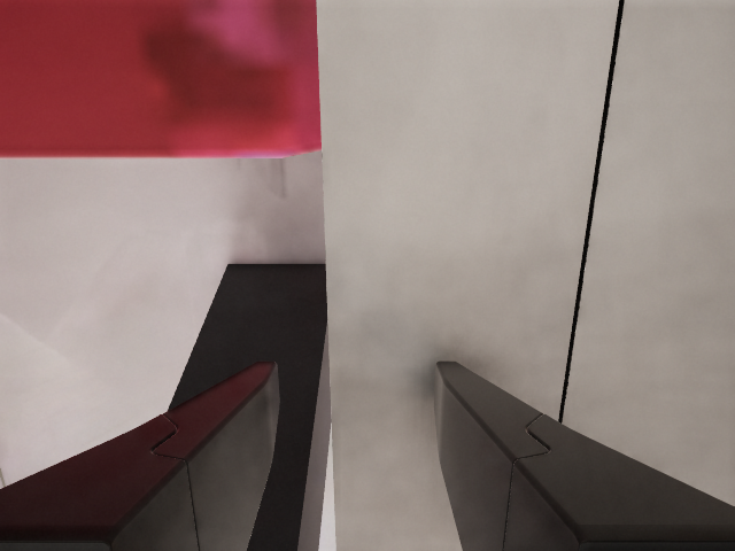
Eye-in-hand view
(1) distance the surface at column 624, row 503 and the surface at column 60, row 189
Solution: Roughly 37.4 inches
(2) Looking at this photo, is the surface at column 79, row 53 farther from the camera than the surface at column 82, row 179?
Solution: No
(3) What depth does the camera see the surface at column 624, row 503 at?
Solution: Roughly 3.1 inches
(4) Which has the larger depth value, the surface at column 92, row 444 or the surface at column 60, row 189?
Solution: The surface at column 92, row 444
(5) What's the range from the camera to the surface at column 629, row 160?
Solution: Roughly 5.2 inches
